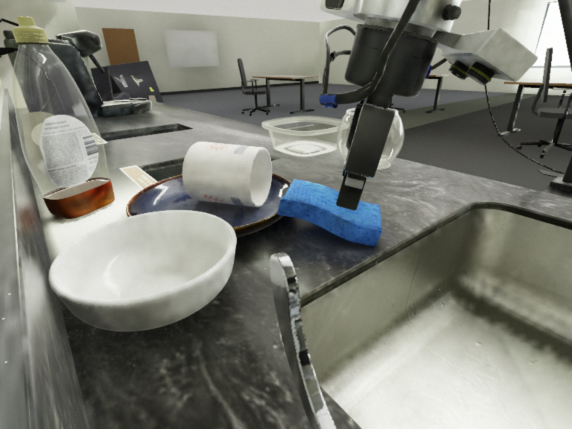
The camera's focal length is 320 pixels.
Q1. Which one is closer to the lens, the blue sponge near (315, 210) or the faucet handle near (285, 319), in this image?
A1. The faucet handle

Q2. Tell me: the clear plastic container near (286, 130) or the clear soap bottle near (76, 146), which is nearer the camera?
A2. The clear soap bottle

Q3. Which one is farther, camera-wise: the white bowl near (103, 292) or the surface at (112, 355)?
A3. The white bowl near (103, 292)

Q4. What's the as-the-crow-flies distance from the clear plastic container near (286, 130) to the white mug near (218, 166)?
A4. 287mm

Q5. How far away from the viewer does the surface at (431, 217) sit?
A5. 414mm

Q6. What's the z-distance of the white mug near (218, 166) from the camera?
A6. 403mm

